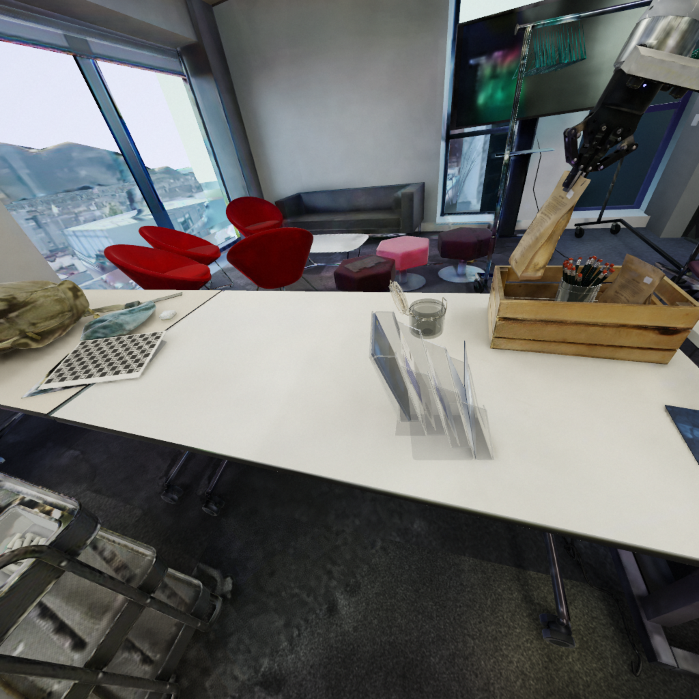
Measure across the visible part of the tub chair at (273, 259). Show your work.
True size ≈ 62.2 cm
Endpoints: (227, 259), (307, 259)
Apparent size = 307 − 227 = 80 px
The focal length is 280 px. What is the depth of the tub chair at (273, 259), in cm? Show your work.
Distance = focal length × true size / apparent size = 280 × 62.2 / 80 = 217.7 cm
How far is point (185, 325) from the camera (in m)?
1.055
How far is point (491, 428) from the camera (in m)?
0.542
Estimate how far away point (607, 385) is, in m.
0.590
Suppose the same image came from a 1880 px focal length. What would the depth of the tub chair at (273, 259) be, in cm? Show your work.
Distance = focal length × true size / apparent size = 1880 × 62.2 / 80 = 1461.7 cm
